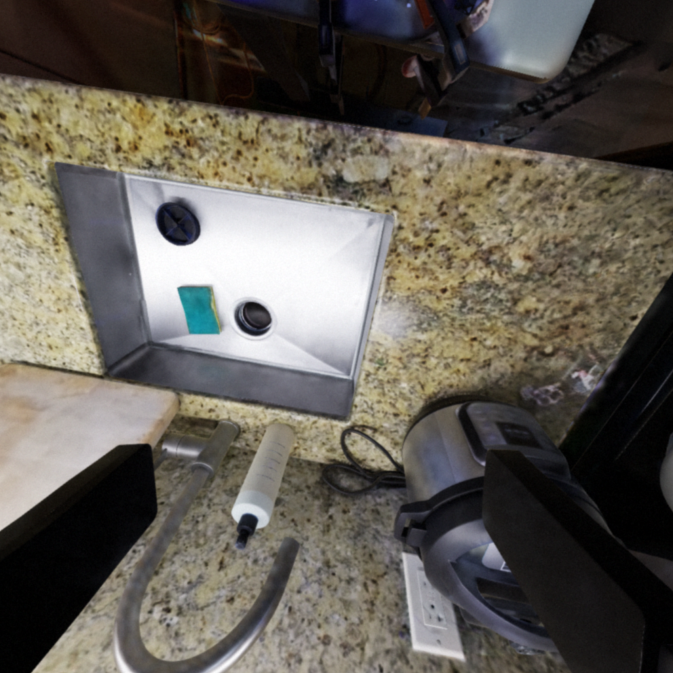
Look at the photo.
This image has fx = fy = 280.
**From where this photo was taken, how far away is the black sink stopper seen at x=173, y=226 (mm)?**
552mm

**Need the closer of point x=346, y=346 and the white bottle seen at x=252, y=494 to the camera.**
the white bottle seen at x=252, y=494

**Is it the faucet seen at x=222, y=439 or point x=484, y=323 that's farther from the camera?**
the faucet seen at x=222, y=439

